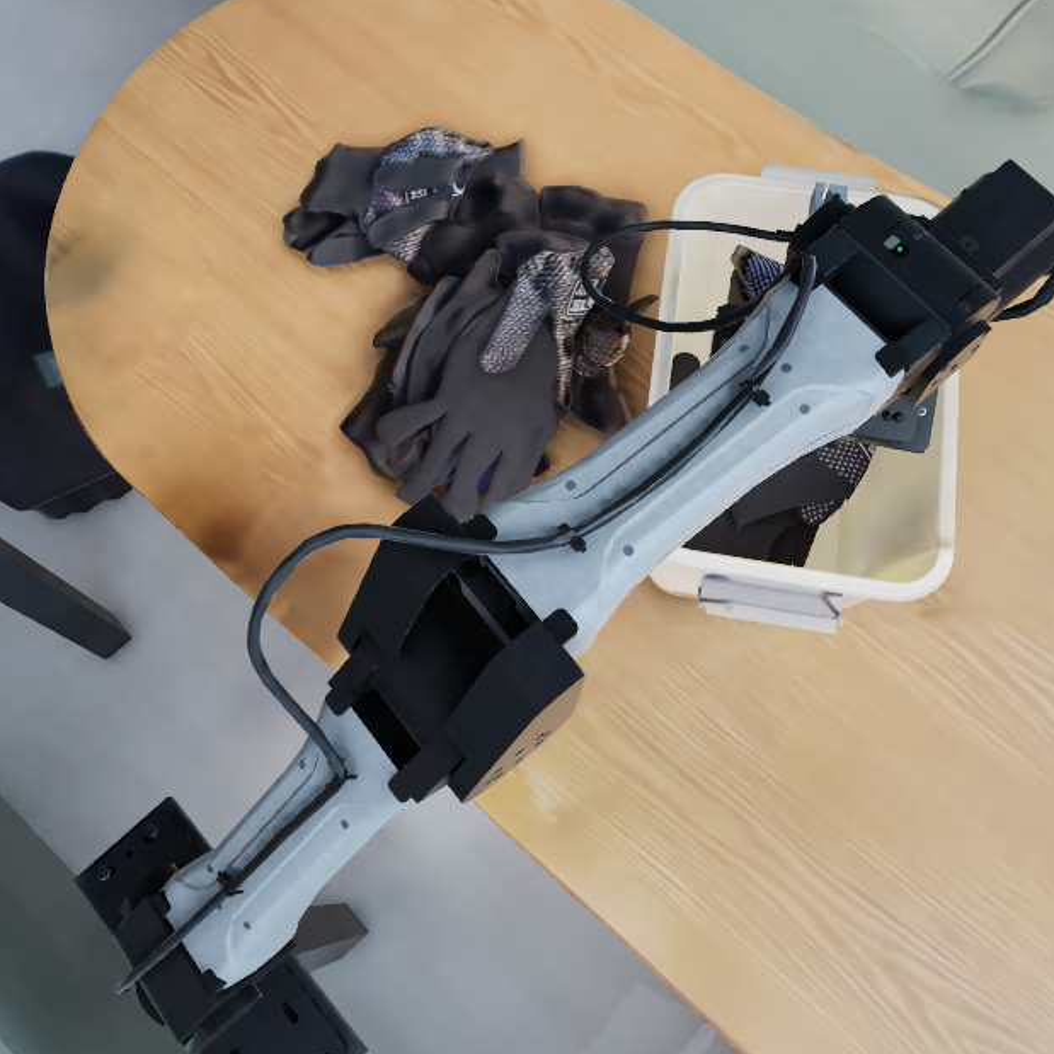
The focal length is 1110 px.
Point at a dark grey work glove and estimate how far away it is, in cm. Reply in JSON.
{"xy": [523, 421], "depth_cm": 79.4}
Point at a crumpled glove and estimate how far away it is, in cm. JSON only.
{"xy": [564, 295], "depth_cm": 81.2}
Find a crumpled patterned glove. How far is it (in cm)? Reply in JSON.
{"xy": [407, 201], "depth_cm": 89.7}
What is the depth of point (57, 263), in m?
0.919
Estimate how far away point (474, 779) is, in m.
0.447
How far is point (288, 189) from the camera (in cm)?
93.5
